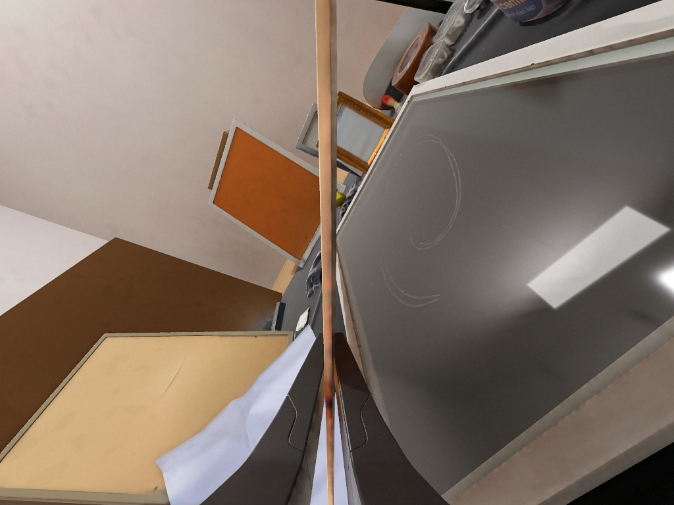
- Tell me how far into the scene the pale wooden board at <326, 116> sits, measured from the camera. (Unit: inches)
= 2.2
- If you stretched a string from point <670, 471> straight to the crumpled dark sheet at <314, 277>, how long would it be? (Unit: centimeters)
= 69.2
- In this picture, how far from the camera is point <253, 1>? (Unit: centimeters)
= 98.3
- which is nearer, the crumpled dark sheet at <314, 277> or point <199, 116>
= crumpled dark sheet at <314, 277>
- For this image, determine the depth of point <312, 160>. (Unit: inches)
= 52.4
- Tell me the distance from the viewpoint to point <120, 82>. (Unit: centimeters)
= 111.7
